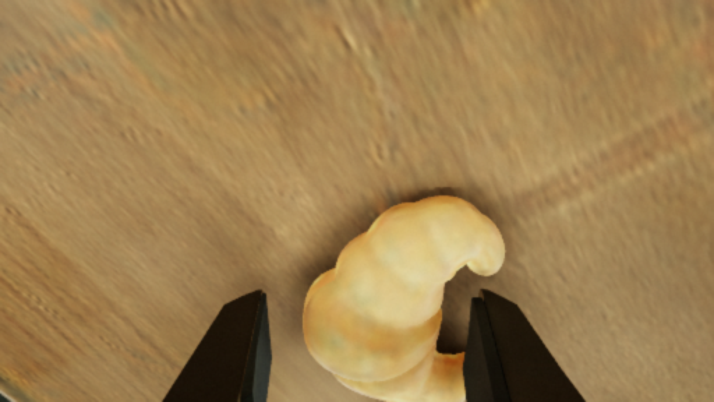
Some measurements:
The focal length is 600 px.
The camera is separated from the toy croissant at (388, 289) by 0.133 m.
From the lens, the spot at (398, 373) is about 0.142 m away.
Looking at the spot at (333, 49) and the spot at (246, 254), the one further back is the spot at (246, 254).
Of the spot at (591, 316) and the spot at (612, 189), the one in front from the camera's view is the spot at (612, 189).
The z-distance from the camera to the spot at (439, 254) is 0.132 m.
